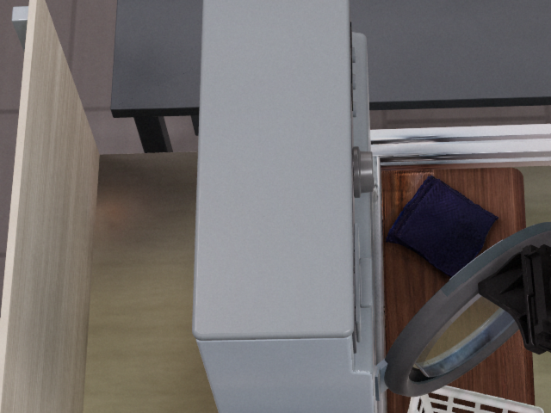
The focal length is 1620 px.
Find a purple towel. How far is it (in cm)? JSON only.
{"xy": [431, 222], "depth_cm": 198.3}
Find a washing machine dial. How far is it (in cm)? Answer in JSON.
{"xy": [365, 169], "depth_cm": 153.0}
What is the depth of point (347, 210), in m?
1.472
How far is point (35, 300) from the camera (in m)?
1.793
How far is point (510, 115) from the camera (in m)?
3.040
